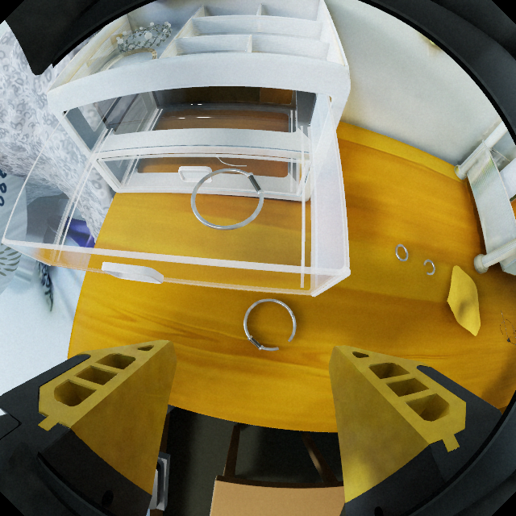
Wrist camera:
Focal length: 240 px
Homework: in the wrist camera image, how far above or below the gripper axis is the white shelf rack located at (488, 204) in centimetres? Just 5.6 cm up.
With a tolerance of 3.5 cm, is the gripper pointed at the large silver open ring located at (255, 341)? no
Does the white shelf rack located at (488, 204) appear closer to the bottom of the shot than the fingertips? No.
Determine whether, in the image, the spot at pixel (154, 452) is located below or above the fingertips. The spot at pixel (154, 452) appears below the fingertips in the image.
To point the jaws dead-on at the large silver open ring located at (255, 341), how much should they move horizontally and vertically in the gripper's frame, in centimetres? To center the large silver open ring located at (255, 341) on the tool axis, the gripper moves 0.1 cm to the left and 7.7 cm down.
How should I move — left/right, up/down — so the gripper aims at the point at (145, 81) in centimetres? Adjust 7.2 cm to the left and 13.5 cm up.
